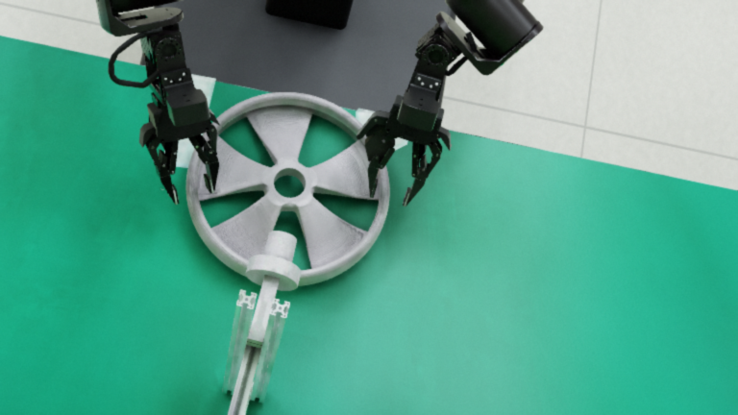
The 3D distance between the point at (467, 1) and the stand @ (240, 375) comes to 0.58 m.
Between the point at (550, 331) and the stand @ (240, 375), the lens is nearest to the stand @ (240, 375).
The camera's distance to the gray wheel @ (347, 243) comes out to 2.29 m.
